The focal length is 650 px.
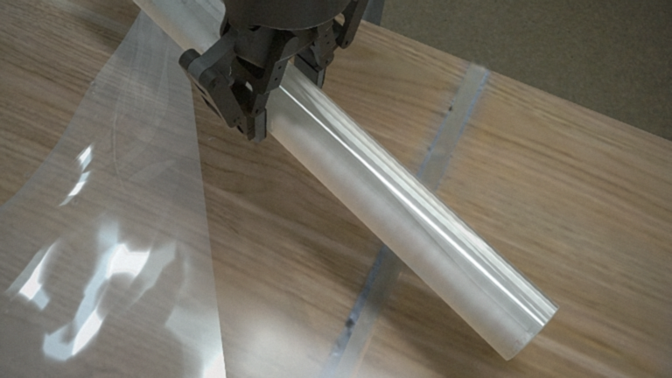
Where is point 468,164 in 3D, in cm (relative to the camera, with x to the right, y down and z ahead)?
(10.8, -2.0, 52.7)

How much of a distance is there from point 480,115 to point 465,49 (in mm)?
1266

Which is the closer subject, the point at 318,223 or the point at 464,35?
the point at 318,223

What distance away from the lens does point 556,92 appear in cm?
170.8

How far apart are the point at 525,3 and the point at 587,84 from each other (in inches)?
12.27

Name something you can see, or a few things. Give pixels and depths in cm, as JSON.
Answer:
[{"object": "cling film roll", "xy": [389, 211], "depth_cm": 39.3}]

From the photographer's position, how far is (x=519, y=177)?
20.66 inches

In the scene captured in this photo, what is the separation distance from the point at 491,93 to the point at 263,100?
9.63 inches

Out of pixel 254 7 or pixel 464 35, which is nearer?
pixel 254 7

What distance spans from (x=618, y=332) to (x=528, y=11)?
154.9 centimetres

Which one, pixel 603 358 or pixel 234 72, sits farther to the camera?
pixel 603 358

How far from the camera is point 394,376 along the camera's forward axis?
43.8cm

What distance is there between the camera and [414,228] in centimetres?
38.7

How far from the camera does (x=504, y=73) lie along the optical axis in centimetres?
172.6

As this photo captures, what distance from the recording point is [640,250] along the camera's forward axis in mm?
500

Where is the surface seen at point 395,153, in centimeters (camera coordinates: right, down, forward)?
(4.9, -2.9, 52.7)

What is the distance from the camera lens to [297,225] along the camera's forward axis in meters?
0.488

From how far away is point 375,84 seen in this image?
56.0 cm
